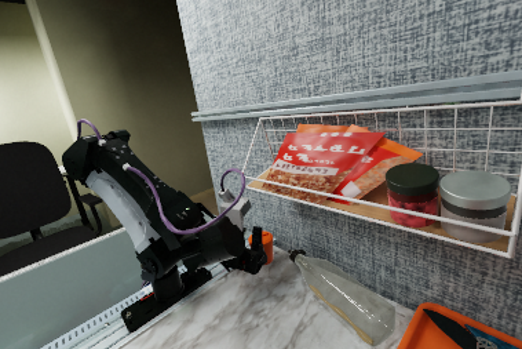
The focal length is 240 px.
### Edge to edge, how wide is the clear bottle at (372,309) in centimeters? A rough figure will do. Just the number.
7

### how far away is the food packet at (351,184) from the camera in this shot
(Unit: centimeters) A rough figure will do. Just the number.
40

